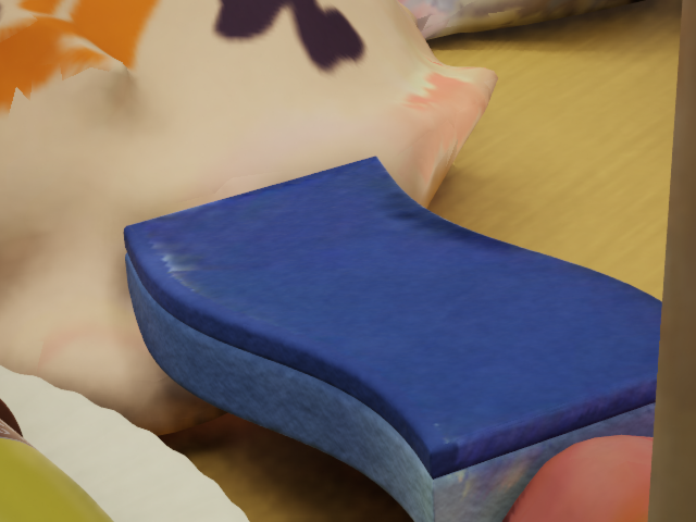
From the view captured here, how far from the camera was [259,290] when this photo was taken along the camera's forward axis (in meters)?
0.447

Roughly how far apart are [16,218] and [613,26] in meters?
0.235

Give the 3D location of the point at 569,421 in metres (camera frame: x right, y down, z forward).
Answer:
(0.036, 0.026, 0.402)

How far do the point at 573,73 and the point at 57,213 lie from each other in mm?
194

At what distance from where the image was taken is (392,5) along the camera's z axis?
571mm

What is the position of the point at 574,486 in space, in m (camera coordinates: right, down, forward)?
(0.035, 0.035, 0.381)

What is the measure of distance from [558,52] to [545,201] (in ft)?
0.304

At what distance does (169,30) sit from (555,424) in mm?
156

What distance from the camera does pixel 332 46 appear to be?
0.531 metres

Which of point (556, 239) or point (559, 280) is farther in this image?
point (556, 239)

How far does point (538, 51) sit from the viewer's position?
0.655 meters

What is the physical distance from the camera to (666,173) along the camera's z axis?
0.586 m

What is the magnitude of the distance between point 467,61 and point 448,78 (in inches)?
3.82

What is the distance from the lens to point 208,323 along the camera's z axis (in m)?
0.442

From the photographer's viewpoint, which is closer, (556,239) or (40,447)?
(40,447)

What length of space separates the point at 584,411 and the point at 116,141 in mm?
135

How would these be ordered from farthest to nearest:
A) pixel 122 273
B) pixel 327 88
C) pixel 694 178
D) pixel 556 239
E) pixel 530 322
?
pixel 556 239, pixel 327 88, pixel 122 273, pixel 530 322, pixel 694 178

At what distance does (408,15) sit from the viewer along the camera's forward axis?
0.589m

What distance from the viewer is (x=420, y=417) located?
15.72 inches

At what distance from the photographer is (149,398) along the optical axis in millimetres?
466

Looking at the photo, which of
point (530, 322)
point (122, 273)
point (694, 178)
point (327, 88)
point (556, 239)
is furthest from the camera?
point (556, 239)

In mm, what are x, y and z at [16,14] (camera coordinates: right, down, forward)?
(-67, -50, 503)
